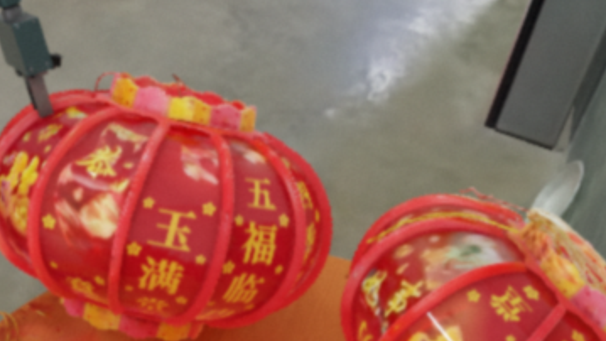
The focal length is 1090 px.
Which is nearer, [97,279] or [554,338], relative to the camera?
[554,338]

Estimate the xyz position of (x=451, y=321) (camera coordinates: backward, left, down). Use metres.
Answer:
(-1.588, -0.216, 0.220)

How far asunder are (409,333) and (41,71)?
69.9 cm

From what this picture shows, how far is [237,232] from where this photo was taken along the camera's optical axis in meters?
1.695

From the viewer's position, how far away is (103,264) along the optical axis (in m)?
1.668

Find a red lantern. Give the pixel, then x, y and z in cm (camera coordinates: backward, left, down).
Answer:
[167,260], at (-166.7, 20.7, 13.9)

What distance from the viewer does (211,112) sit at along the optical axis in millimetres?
1799

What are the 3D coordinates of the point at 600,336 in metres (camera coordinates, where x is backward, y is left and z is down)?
(-1.638, -0.443, 0.248)

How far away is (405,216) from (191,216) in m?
0.388

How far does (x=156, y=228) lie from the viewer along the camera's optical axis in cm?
165.0

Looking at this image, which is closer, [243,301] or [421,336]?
[421,336]

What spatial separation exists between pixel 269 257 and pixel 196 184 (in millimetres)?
174

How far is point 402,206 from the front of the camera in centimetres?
186.2

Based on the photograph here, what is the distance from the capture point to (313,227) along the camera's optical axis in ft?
6.138

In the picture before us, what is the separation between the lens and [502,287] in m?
1.620

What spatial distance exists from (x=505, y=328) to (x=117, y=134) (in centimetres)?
66.9

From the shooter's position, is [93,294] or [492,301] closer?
[492,301]

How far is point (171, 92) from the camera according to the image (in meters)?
2.023
